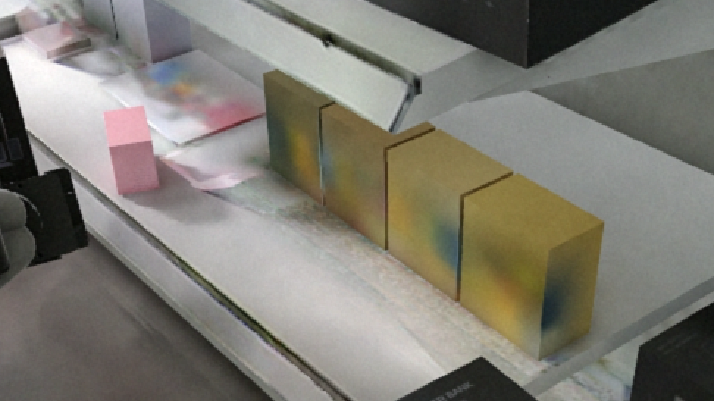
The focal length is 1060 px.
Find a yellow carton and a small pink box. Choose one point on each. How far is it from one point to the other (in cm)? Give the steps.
Yellow carton: at (547, 260), depth ≈ 77.4 cm
Small pink box: at (130, 176), depth ≈ 105.1 cm
Offset across the image ≈ 36.1 cm
Depth offset = 105.1 - 77.4 = 27.7 cm
Distance = √(offset across the image² + depth offset²) = √(36.1² + 27.7²) = 45.5 cm
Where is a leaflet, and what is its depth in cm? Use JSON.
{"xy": [204, 93], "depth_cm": 122.0}
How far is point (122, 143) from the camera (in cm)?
103.1
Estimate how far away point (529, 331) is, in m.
0.824
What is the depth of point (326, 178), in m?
0.997
